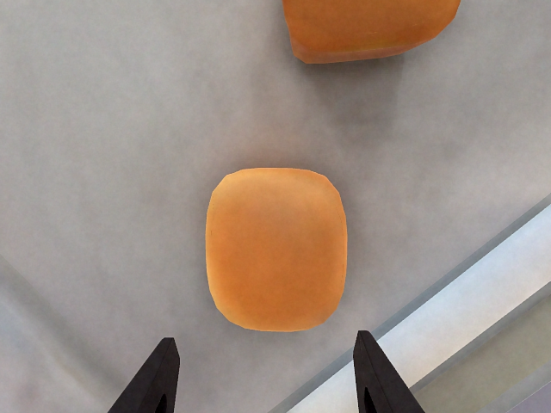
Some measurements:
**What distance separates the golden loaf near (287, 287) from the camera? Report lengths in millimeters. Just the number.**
112

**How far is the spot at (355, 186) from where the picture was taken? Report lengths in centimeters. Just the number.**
15.9

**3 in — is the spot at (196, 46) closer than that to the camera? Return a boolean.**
False

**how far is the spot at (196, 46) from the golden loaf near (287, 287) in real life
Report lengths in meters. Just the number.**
0.107

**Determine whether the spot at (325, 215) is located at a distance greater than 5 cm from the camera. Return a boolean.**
True

